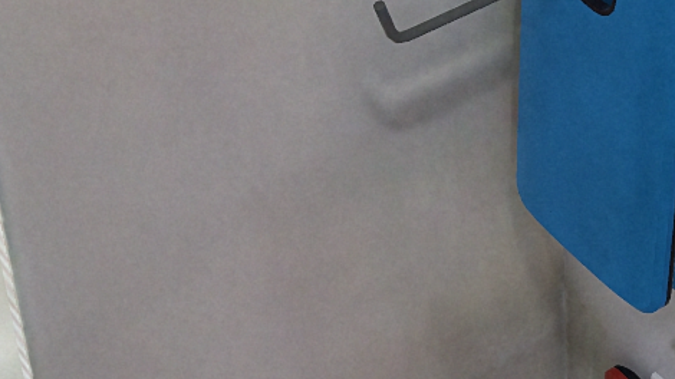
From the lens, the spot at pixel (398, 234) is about 83 cm away.
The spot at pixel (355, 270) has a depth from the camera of 83 cm.
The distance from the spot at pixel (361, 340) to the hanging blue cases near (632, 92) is 17 cm.
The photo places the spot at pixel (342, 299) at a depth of 84 cm.
